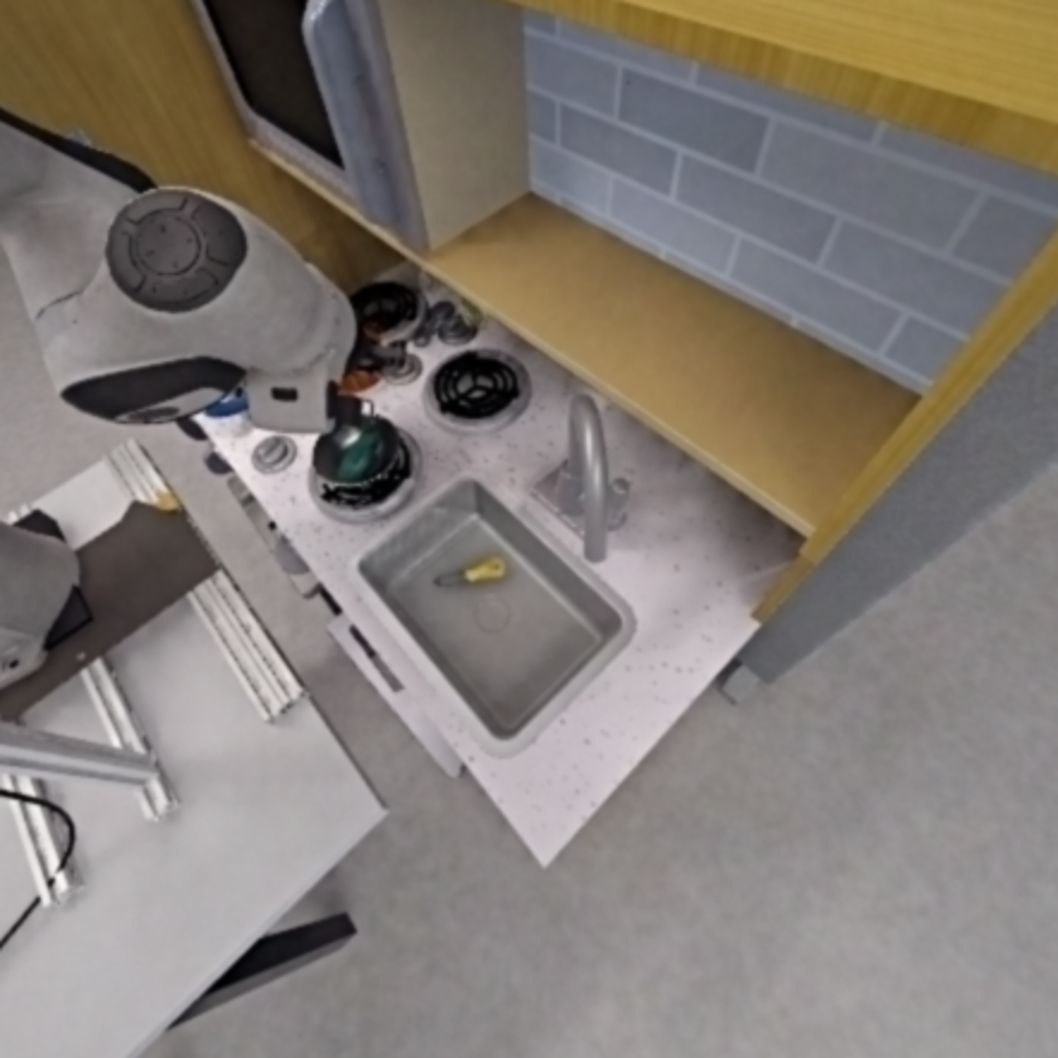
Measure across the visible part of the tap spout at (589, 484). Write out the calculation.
True size: about 13.0 cm
Endpoints: (582, 393), (595, 562)
Size in the image = sqrt((595 - 582)^2 + (562 - 393)^2) = 169 px
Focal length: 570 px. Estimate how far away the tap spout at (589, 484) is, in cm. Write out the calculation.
Distance = focal length * true size / size in the image = 570 * 13.0 / 169 = 43.8 cm
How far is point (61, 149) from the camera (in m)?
0.340
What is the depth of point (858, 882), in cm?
89.6
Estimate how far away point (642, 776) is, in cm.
100.1
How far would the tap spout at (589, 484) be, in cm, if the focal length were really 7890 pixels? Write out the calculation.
Distance = focal length * true size / size in the image = 7890 * 13.0 / 169 = 606.9 cm
